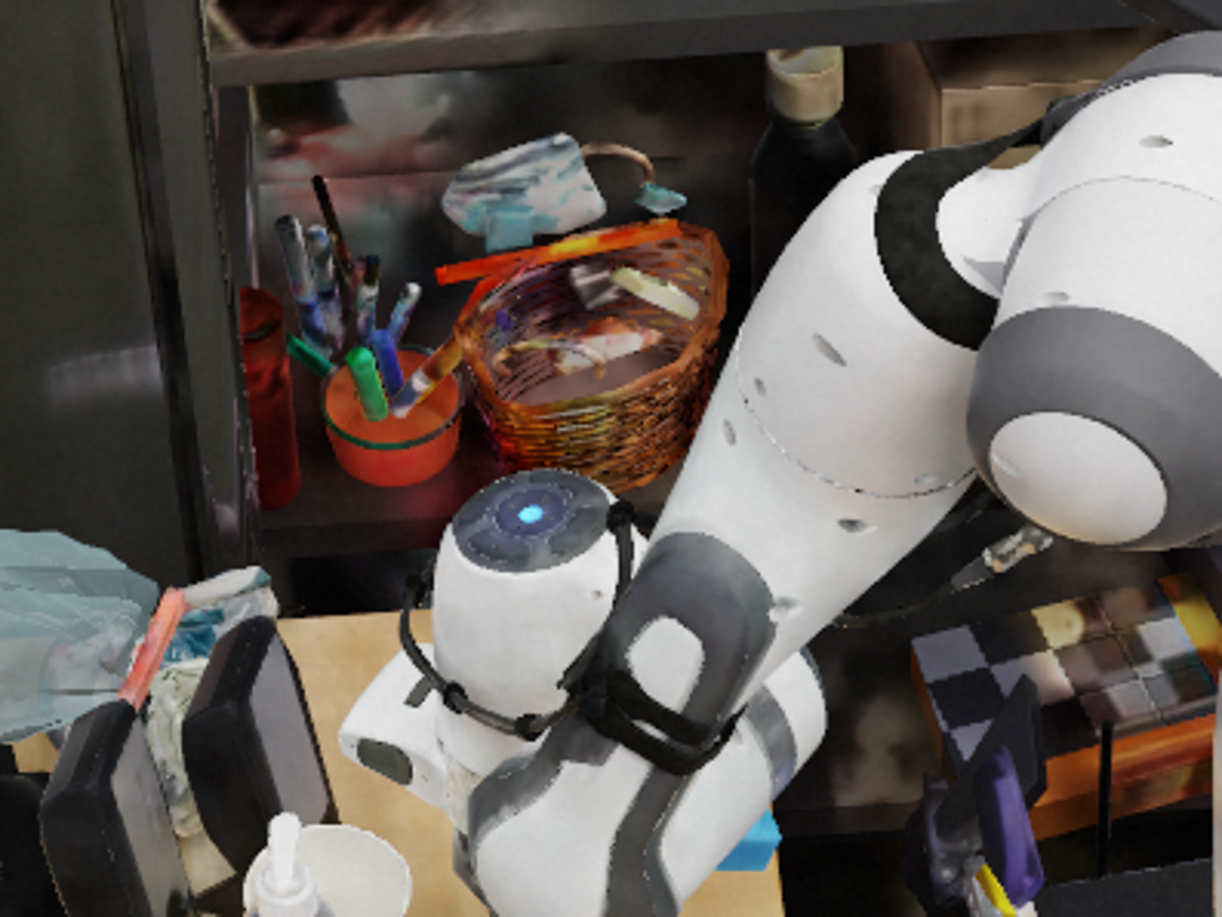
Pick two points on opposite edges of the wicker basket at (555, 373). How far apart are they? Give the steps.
Physical span ~ 15.2 cm
Edges: (574, 234), (636, 488)
Span in pixels = sqrt((636 - 574)**2 + (488 - 234)**2) = 261 px
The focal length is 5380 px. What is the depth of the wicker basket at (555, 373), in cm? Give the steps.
Depth = focal length * physical span / span in pixels = 5380 * 15.2 / 261 = 313.3 cm
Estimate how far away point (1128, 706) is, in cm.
333.0
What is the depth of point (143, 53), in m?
2.878
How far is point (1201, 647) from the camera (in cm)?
335.8
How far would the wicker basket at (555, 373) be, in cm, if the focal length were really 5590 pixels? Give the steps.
Depth = focal length * physical span / span in pixels = 5590 * 15.2 / 261 = 325.5 cm
